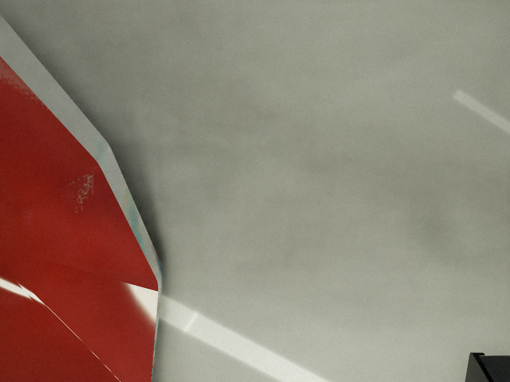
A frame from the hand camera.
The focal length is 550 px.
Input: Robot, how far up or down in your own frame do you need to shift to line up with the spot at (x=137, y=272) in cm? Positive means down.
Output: -1.1
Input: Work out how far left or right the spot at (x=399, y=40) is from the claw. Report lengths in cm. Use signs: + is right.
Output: +3.3
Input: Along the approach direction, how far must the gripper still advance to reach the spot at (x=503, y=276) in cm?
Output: 1.7
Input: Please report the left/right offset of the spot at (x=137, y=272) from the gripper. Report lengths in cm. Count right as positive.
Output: -1.5
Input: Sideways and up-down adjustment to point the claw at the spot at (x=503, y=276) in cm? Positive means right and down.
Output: +5.9, -0.7
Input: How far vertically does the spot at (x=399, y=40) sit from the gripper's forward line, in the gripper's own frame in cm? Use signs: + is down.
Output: -5.4
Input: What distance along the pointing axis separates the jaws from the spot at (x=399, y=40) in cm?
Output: 1.8
